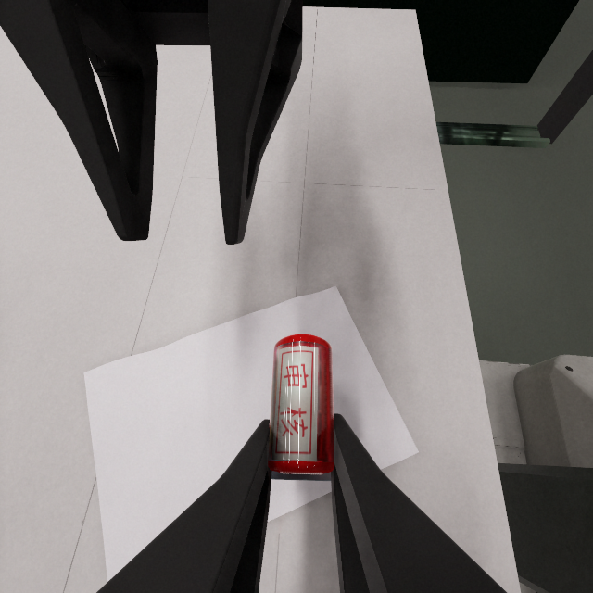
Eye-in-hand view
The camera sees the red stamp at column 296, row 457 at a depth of 0.087 metres.
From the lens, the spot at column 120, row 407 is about 0.174 metres away.
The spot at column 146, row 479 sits 0.160 metres from the camera.
